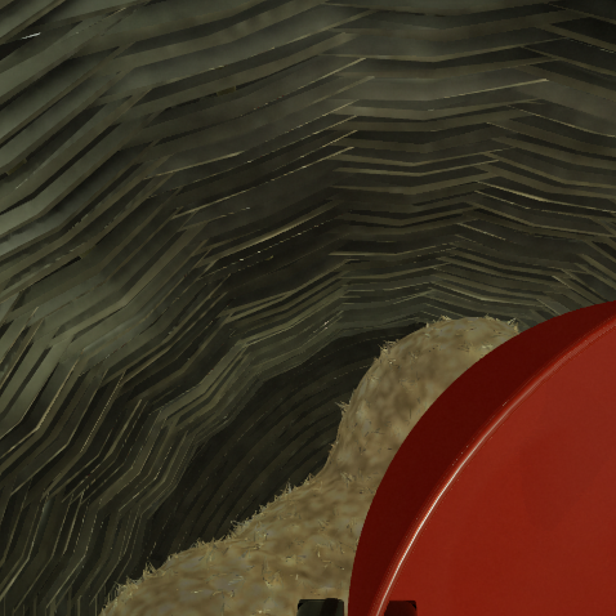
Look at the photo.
(1) What distance is the spot at pixel x=27, y=401 from the camera at in centimetres? Answer in a sentence.
Solution: The distance from the camera to the spot at pixel x=27, y=401 is 16.2 cm.
(2) which of the spot at pixel x=369, y=313 and the spot at pixel x=34, y=120 does the camera see from farther away
Answer in a sentence.
Solution: Of the spot at pixel x=369, y=313 and the spot at pixel x=34, y=120, the camera is farther from the spot at pixel x=369, y=313.
(3) At what distance from the camera does the spot at pixel x=83, y=84 appear in centimetres? Answer in a sentence.
Solution: The image puts the spot at pixel x=83, y=84 at a depth of 11.4 cm.
(4) From where this photo was taken, how far away is the spot at pixel x=539, y=304 in centimetres? Answer in a sentence.
Solution: The range from the camera to the spot at pixel x=539, y=304 is 23.6 cm.
(5) whether the spot at pixel x=182, y=285 is farther from the viewer than the spot at pixel x=19, y=107
Solution: Yes
